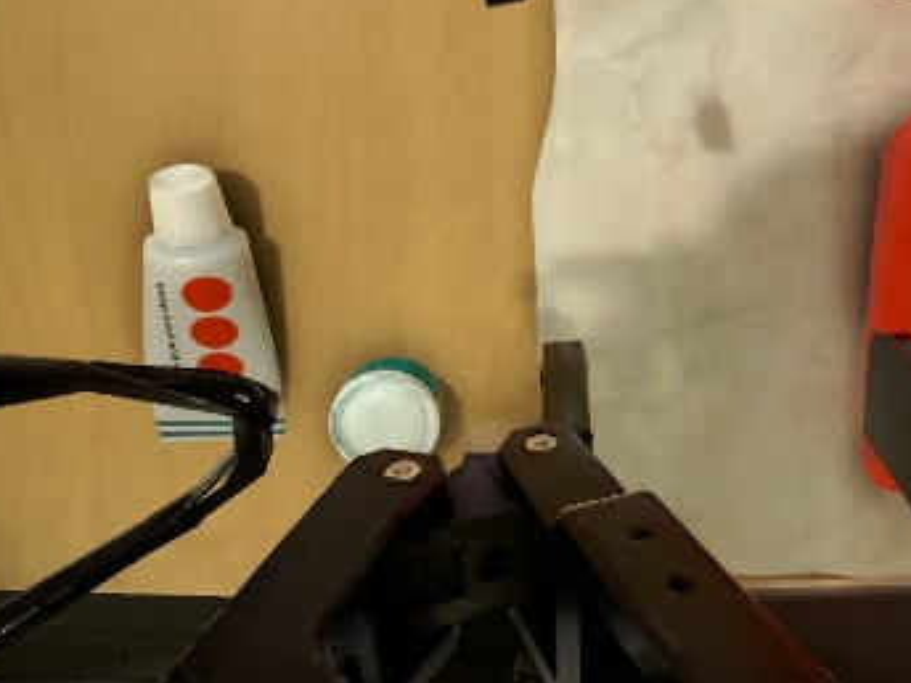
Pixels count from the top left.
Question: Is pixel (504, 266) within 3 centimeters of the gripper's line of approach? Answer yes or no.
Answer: No.

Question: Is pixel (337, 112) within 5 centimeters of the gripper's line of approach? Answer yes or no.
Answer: No.

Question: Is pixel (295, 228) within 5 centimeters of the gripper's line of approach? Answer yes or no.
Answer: No.

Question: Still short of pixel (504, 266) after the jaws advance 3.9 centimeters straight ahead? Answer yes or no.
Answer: Yes.

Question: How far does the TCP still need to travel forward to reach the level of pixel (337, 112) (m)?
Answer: 0.077

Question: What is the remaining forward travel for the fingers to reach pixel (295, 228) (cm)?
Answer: 7.6

